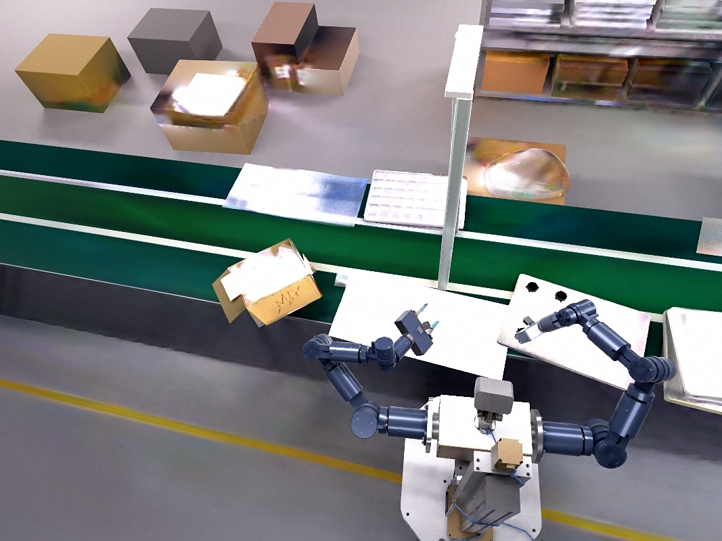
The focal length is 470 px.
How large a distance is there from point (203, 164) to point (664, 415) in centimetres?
272.7

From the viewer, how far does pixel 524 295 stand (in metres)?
2.010

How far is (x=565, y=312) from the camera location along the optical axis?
1582 millimetres

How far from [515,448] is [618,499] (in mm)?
1487

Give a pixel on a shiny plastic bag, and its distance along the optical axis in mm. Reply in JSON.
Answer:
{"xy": [537, 163], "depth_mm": 2524}

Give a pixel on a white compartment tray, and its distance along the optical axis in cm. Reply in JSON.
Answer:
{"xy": [424, 197], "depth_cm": 235.4}

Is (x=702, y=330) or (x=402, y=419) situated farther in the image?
(x=702, y=330)

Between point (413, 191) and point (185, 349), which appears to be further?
point (185, 349)

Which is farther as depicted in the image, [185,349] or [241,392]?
[185,349]

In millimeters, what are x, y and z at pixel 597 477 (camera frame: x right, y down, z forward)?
(1103, 969, 2219)

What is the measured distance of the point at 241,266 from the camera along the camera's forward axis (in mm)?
2050

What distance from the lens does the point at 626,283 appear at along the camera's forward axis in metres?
2.036

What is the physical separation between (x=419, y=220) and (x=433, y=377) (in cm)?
86.6

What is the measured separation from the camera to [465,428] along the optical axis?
1.553 metres

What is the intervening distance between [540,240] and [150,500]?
226.4cm

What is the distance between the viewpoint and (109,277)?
7.526 feet

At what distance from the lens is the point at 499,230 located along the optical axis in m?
2.236

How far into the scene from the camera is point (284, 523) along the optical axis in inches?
87.98

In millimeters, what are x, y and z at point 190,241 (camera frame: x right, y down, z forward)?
(-853, -147, 2375)
